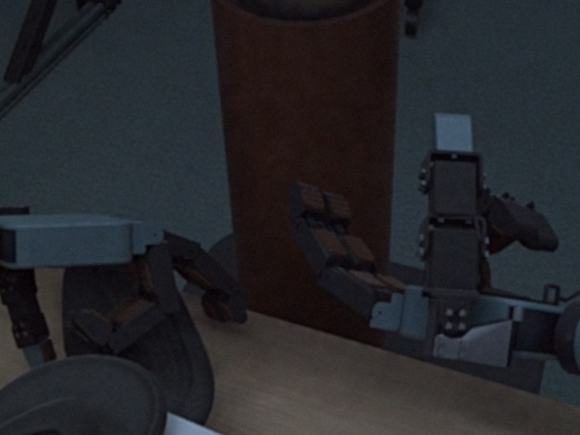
Judging by depth only, is the spot at column 404, row 177 nearer to the viewer than the spot at column 274, row 232? True or false? -> false
which one is more distant the spot at column 149, row 382 or the spot at column 69, row 323 -> spot at column 69, row 323
Which is farther from the spot the photo was taken from, the spot at column 415, row 350 or the spot at column 144, row 250? -> spot at column 415, row 350
I'd like the distance from the camera to the spot at column 25, row 81. Answer in centimeters. -> 216.9
I need the actual distance from the spot at column 144, row 250 to the spot at column 69, row 323, not the on-screen one. Answer in centimeters. -> 7.8
